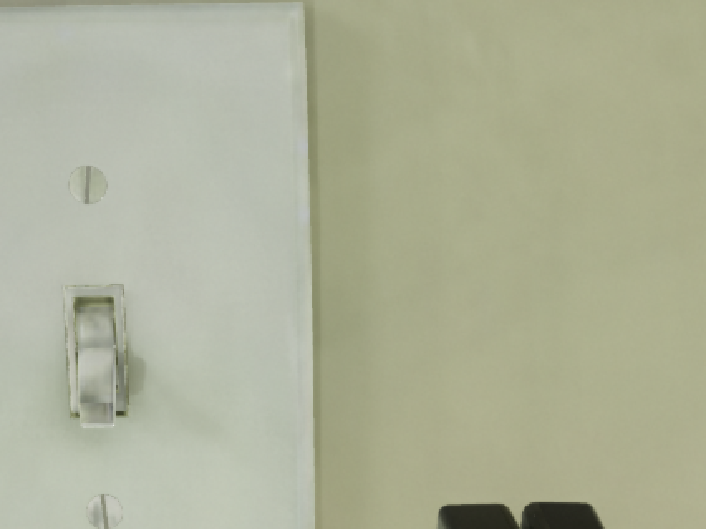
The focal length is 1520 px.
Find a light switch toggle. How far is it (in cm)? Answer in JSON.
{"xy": [90, 344], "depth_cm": 28.1}
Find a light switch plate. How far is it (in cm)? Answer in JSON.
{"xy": [131, 199], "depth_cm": 27.7}
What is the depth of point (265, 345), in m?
0.282
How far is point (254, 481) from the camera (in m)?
0.287
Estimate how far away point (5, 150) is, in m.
0.274
